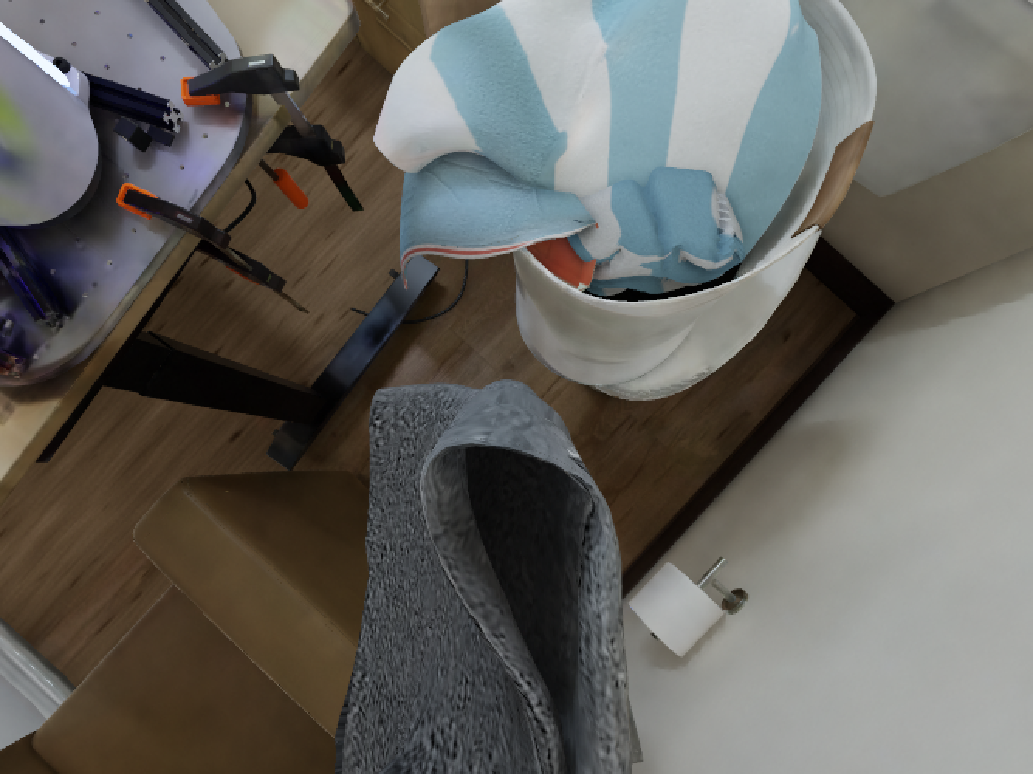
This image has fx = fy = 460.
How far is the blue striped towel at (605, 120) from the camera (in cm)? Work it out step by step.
Physical size: about 45.4 cm
Endpoints: (396, 166), (822, 74)
Apparent size = sqrt((822 - 396)^2 + (166 - 74)^2) = 436 px
Depth = focal length * physical size / apparent size = 460 * 45.4 / 436 = 47.9 cm
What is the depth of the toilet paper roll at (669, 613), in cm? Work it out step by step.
Physical size: about 10.2 cm
Endpoints: (652, 631), (697, 586)
Apparent size = sqrt((697 - 652)^2 + (631 - 586)^2) = 64 px
Depth = focal length * physical size / apparent size = 460 * 10.2 / 64 = 73.3 cm
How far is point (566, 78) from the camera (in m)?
0.478
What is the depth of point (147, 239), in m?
0.467
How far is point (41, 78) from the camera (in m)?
0.397
